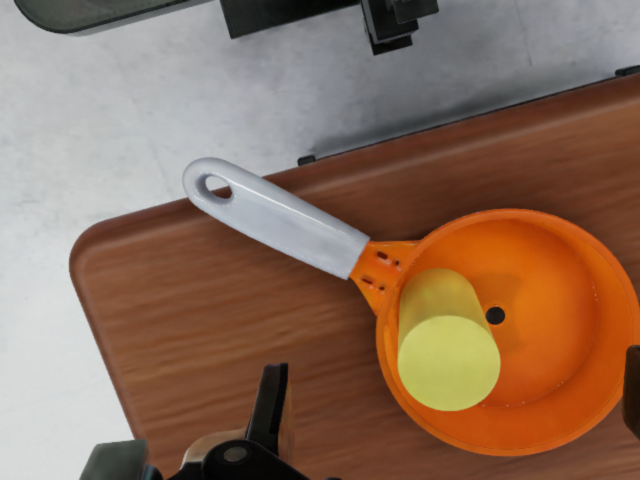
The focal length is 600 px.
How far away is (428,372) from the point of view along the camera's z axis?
0.574ft

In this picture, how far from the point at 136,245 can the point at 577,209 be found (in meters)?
0.169

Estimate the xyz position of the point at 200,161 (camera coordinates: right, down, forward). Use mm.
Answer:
(-39, -25, 195)

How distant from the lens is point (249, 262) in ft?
0.767

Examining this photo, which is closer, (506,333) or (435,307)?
(435,307)

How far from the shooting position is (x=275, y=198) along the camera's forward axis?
0.641 ft

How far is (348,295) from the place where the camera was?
0.236 meters

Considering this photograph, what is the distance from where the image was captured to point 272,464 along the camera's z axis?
106mm

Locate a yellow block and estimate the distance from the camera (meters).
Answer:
(439,361), 0.174 meters

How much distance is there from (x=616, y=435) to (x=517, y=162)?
4.90 inches

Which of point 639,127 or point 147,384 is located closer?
point 639,127

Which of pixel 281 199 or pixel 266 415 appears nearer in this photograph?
pixel 266 415

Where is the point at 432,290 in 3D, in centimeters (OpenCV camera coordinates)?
(3.7, 1.7, 19.9)

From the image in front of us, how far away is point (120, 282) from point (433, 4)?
0.536ft

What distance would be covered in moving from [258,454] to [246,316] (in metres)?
0.131

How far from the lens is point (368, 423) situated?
24.9 cm

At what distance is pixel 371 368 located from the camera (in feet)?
0.798

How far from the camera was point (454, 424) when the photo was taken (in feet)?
0.735
